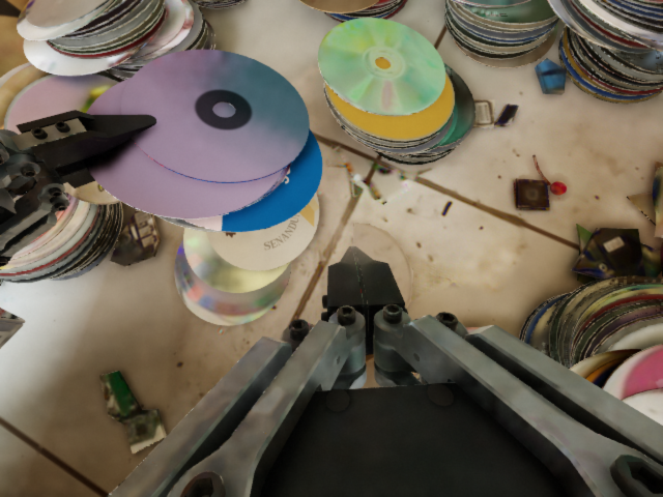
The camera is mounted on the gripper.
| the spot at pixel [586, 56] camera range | 10.1 inches. |
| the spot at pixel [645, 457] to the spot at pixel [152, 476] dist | 2.5 inches. |
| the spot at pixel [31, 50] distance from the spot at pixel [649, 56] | 23.1 inches. |
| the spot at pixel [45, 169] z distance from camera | 5.7 inches. |
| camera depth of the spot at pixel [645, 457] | 1.3 inches. |
